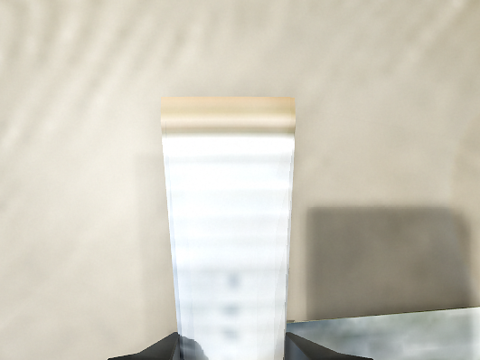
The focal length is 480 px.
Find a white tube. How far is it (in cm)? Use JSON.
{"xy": [240, 342], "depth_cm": 11.5}
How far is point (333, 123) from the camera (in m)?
0.159
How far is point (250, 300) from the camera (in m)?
0.117
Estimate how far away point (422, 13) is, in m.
0.160
